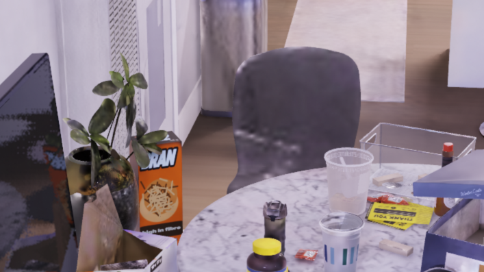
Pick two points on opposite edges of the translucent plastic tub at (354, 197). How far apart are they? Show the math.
Real size ~ 9.9 cm
Edge pixels: (327, 178), (368, 182)
Size in the image = sqrt((368 - 327)**2 + (182 - 178)**2) = 41 px
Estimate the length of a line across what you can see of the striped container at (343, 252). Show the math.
Real size ~ 7.5 cm
Edge pixels: (323, 252), (357, 253)
Size in the image = sqrt((357 - 323)**2 + (253 - 252)**2) = 34 px
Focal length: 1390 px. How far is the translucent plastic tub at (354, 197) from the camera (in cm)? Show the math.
Depth = focal length * real size / size in the image = 1390 * 9.9 / 41 = 335.6 cm
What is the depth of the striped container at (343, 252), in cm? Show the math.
Depth = focal length * real size / size in the image = 1390 * 7.5 / 34 = 306.6 cm
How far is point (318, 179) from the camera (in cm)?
356.7
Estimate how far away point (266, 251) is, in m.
2.841
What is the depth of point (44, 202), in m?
2.993
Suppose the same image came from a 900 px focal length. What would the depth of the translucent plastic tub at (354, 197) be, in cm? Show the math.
Depth = focal length * real size / size in the image = 900 * 9.9 / 41 = 217.3 cm
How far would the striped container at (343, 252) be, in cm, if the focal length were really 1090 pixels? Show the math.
Depth = focal length * real size / size in the image = 1090 * 7.5 / 34 = 240.4 cm
